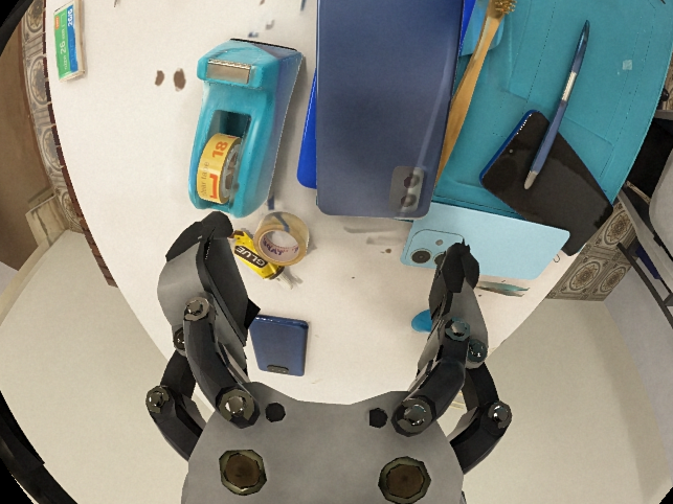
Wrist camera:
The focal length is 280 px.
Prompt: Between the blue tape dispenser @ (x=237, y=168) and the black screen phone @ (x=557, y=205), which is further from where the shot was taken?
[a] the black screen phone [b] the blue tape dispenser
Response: [a] the black screen phone

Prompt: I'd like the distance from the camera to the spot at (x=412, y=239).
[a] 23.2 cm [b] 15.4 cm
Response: [a] 23.2 cm

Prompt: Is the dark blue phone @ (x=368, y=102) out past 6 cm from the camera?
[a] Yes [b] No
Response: [a] Yes

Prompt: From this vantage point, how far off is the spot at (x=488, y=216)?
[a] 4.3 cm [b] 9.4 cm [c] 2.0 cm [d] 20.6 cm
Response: [d] 20.6 cm

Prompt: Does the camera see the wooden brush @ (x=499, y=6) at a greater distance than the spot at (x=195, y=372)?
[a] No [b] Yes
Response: [b] Yes

